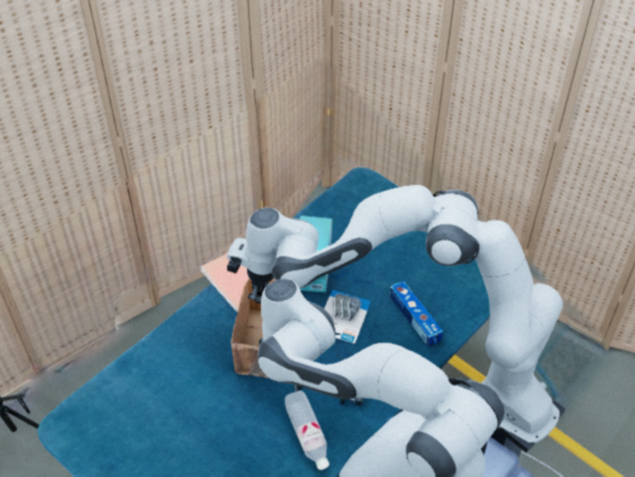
please estimate depth for the correction tape pack at x=347, y=324
[A] 17.5 feet [B] 8.8 feet
B
Camera distance of the clear plastic bottle at x=304, y=418?
[A] 3.6 feet [B] 7.9 feet [C] 17.1 feet
B
Tell me if the blue cookie box at x=414, y=306 is nearer to the camera than 20 feet.
[A] No [B] Yes
B
At what distance from the camera does the spot at x=525, y=195 appear?
[A] 5.1 feet [B] 10.6 feet
B
